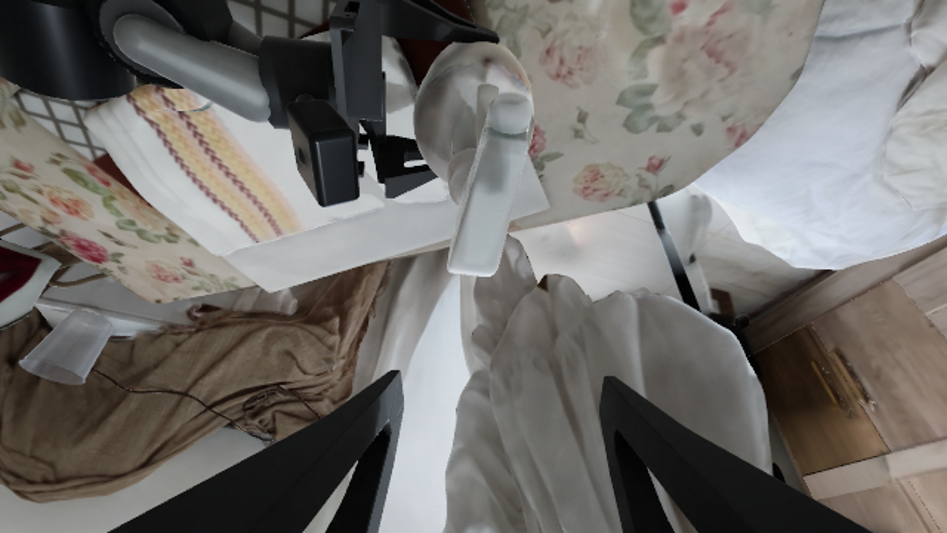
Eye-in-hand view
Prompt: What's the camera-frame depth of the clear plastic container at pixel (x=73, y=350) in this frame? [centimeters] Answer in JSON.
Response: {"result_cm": 81.0}

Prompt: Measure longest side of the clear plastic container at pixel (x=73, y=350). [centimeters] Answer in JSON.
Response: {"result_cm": 15.3}

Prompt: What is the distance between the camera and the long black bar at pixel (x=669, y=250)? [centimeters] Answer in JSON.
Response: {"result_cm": 61.0}

